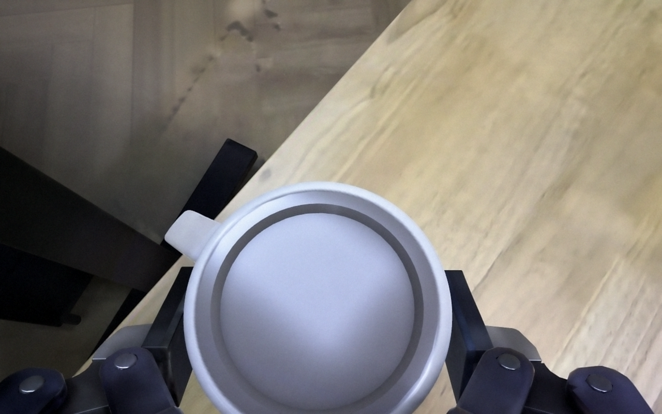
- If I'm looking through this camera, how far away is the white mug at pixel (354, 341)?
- ~12.3 cm.
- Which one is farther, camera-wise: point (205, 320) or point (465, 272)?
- Point (465, 272).
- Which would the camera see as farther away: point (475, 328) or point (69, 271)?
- Point (69, 271).
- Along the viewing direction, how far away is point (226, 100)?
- ~108.1 cm.
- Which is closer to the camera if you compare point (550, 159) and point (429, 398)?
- Point (429, 398).
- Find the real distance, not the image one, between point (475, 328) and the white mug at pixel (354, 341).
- ~3.2 cm.
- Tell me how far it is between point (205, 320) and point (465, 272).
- ~18.3 cm.
